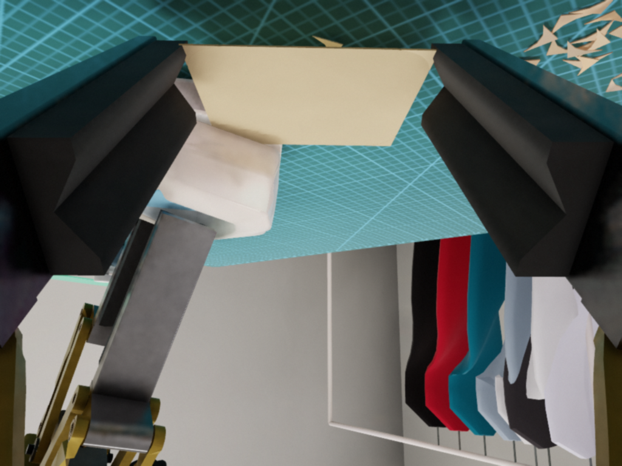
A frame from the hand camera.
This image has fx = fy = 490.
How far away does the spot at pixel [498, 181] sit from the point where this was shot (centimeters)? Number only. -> 8.2
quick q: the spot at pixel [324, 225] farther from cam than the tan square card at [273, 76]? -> yes
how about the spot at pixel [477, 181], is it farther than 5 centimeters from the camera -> yes
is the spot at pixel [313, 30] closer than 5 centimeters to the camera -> no
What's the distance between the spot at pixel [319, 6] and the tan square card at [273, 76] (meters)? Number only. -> 0.020
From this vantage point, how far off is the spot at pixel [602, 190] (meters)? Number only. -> 0.062
